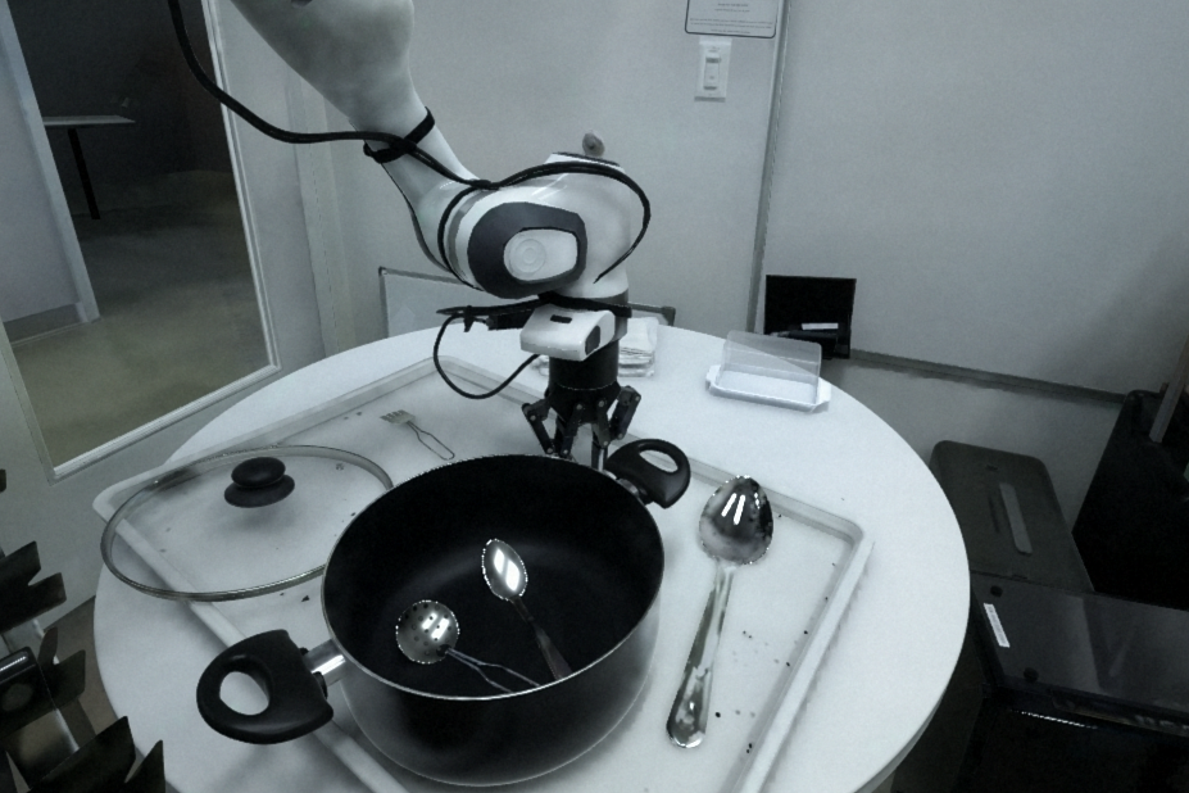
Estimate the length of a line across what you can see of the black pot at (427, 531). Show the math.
True size ≈ 23.8 cm
Edge pixels: (406, 768), (468, 458)
Apparent size = √((468 - 406)² + (768 - 458)²) = 316 px
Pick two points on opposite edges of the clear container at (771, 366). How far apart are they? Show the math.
True size ≈ 13.6 cm
Edge pixels: (721, 358), (819, 374)
Apparent size = √((819 - 721)² + (374 - 358)²) = 99 px
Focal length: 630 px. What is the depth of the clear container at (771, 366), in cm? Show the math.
Depth = focal length · true size / apparent size = 630 · 13.6 / 99 = 86.5 cm
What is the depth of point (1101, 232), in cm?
125.3
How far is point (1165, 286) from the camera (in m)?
1.246
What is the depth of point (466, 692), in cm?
47.0
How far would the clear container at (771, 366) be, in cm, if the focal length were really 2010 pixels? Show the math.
Depth = focal length · true size / apparent size = 2010 · 13.6 / 99 = 276.1 cm
